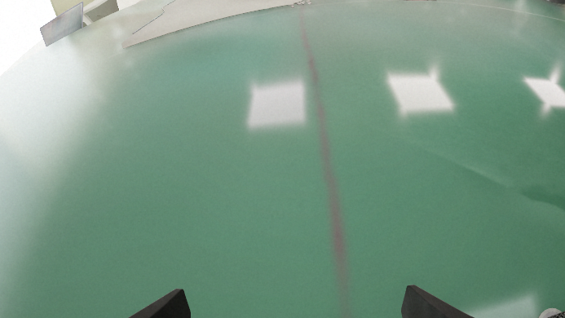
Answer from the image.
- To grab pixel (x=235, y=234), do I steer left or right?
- Left!
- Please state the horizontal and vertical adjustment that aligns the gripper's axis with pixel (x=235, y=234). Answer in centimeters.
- The gripper should go 5.3 centimeters to the left and 5.4 centimeters down.
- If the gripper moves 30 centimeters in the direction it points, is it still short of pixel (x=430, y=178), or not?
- No
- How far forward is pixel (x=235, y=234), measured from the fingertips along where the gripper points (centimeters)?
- About 13.9 centimeters, forward only.
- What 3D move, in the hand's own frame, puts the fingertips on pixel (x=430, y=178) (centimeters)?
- Measured from the fingertips in the end effector's frame, pixel (x=430, y=178) lies 12.7 centimeters to the right, 1.5 centimeters down and 16.5 centimeters forward.
